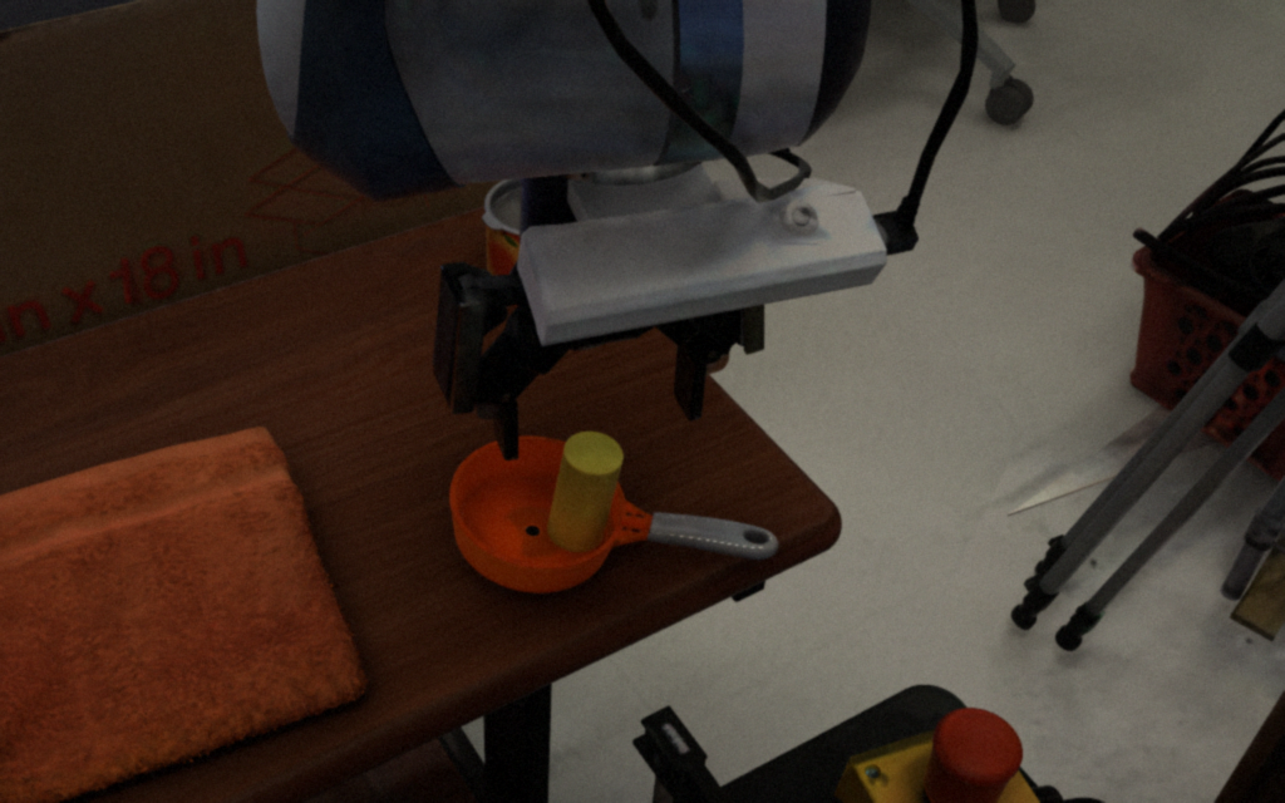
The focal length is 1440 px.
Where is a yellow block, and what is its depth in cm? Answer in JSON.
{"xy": [572, 511], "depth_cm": 71.8}
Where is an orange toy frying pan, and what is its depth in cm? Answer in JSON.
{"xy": [485, 513], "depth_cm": 74.7}
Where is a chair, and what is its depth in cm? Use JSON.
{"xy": [1015, 98], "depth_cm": 245.5}
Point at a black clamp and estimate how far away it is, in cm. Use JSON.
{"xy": [683, 781], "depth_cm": 66.5}
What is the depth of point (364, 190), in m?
0.424
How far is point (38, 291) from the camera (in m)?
0.857
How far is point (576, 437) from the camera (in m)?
0.714
